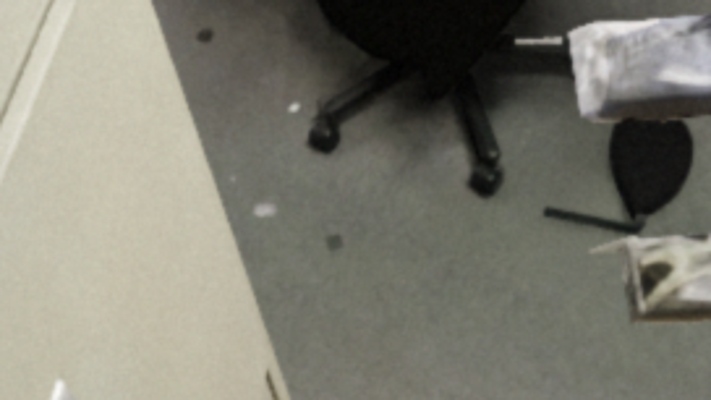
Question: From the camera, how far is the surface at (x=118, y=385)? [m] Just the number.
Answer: 0.341

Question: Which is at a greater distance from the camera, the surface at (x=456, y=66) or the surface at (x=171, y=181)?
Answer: surface at (x=456, y=66)

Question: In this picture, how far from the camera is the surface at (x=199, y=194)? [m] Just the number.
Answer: 0.422

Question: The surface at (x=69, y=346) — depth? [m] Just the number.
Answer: 0.300

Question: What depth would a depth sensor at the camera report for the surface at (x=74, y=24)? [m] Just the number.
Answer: 0.291

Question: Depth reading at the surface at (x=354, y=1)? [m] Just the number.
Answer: 1.991

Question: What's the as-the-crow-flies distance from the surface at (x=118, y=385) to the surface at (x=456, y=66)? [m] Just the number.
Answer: 1.581

